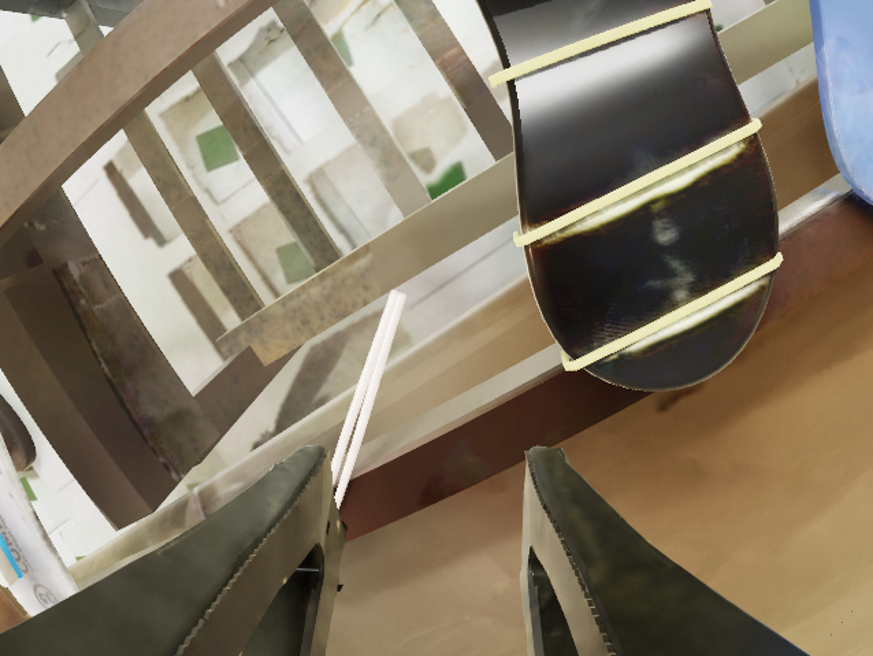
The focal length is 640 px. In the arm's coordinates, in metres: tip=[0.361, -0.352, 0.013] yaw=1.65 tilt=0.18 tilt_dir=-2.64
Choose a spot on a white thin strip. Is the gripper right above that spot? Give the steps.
White thin strip: pixel (376, 348)
Where the gripper would land: (472, 285)
Offset right in the picture ≈ -0.030 m
Offset up in the picture ≈ -0.020 m
Picture right, in the arm's axes = (cos(yaw), sin(yaw)) = (cos(1.65), sin(1.65)) = (-0.079, 0.997)
Picture up, in the arm's axes = (-sin(yaw), cos(yaw)) = (-0.997, -0.079)
Move = offset right × picture right + offset up × picture up = -0.030 × (-0.079, 0.997) + (-0.020) × (-0.997, -0.079) = (0.022, -0.028) m
Target = tip + move = (0.361, -0.352) + (0.022, -0.028) = (0.383, -0.380) m
Distance to move = √(0.022² + (-0.028)²) = 0.036 m
Lined up (within 0.02 m)? 0.036 ≥ 0.02, so no
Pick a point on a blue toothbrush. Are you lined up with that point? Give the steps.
Blue toothbrush: pixel (3, 555)
Where the gripper would land: (472, 285)
Offset right in the picture ≈ -0.213 m
Offset up in the picture ≈ -0.131 m
Picture right, in the arm's axes = (cos(yaw), sin(yaw)) = (cos(1.65), sin(1.65)) = (-0.079, 0.997)
Picture up, in the arm's axes = (-sin(yaw), cos(yaw)) = (-0.997, -0.079)
Move = offset right × picture right + offset up × picture up = -0.213 × (-0.079, 0.997) + (-0.131) × (-0.997, -0.079) = (0.147, -0.202) m
Target = tip + move = (0.361, -0.352) + (0.147, -0.202) = (0.508, -0.554) m
Distance to move = √(0.147² + (-0.202)²) = 0.250 m
Lined up (within 0.02 m)? 0.250 ≥ 0.02, so no
